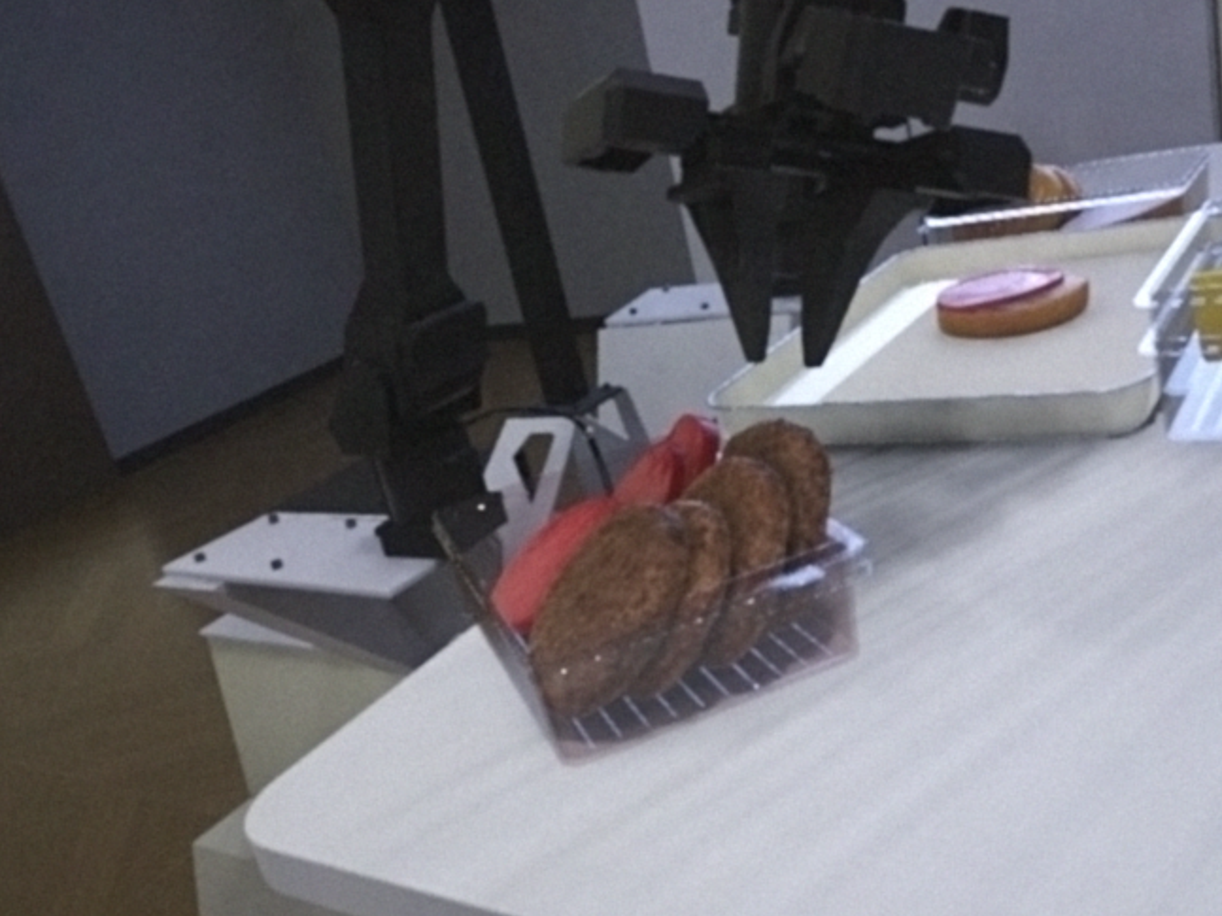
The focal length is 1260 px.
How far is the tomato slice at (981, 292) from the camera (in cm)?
81.1
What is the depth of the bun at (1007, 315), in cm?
78.6
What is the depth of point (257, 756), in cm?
132.5
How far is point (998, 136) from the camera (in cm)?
50.8
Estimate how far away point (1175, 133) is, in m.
1.608
